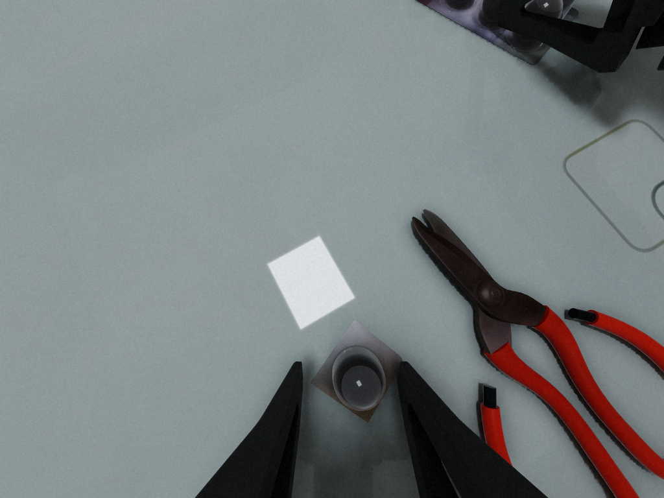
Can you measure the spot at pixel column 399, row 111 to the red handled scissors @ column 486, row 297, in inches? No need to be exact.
5 inches
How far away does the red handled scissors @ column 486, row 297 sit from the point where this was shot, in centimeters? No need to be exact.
12 centimeters
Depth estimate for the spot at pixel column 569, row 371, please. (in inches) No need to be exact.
5 inches
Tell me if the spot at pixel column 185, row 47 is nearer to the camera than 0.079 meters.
nope
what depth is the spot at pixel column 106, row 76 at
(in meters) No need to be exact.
0.17 meters
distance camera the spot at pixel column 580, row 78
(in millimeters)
161 millimeters
